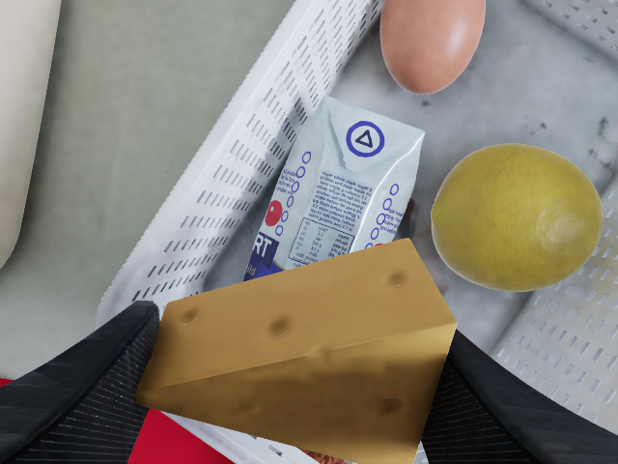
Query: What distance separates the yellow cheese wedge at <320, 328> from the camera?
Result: 4.1 inches
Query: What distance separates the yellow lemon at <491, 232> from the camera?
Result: 6.7 inches
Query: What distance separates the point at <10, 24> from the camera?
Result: 7.4 inches
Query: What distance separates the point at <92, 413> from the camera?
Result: 3.3 inches
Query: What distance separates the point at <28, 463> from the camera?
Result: 2.5 inches
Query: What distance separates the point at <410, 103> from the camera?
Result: 8.7 inches
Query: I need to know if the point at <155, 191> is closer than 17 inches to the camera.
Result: Yep
